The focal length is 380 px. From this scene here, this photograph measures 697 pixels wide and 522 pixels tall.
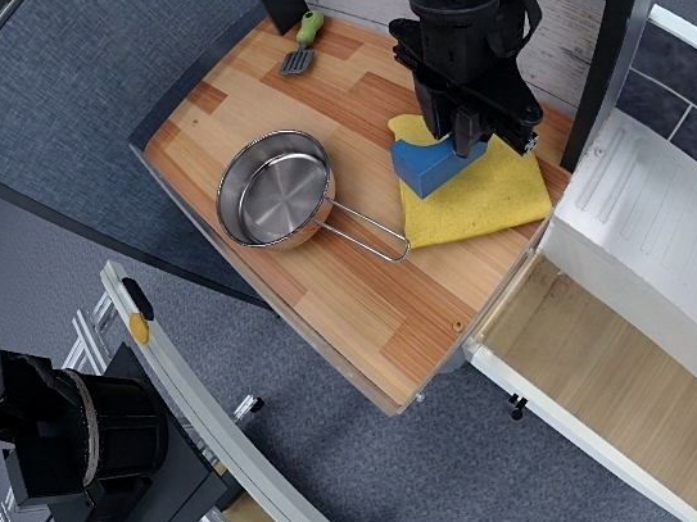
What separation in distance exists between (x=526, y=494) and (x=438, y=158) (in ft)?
2.571

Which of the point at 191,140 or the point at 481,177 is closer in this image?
the point at 481,177

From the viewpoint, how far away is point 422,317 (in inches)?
9.66

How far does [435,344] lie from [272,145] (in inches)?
8.06

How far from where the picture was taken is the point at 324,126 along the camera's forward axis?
317mm

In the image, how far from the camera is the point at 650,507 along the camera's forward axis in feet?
1.753

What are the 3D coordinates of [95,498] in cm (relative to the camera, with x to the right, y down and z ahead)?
(-21.2, 19.7, 22.4)

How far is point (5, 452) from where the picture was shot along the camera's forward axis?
164mm

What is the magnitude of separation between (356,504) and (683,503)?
27.55 inches

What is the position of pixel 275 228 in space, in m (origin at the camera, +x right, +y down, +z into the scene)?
(-0.058, -0.025, 0.299)

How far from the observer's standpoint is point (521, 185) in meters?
0.241

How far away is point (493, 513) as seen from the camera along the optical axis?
0.659 metres

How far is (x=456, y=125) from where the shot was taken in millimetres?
186

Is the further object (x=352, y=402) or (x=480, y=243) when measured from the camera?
(x=352, y=402)

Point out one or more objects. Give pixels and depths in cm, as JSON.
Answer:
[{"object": "brown rectangular panel", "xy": [612, 459], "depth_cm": 26.2}, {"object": "silver metal pan", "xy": [281, 185], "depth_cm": 30.9}, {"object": "blue arch block", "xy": [428, 167], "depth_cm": 21.7}]

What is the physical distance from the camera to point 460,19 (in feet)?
0.385

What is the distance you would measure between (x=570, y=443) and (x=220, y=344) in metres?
0.898

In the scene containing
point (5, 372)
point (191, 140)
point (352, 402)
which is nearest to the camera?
point (5, 372)
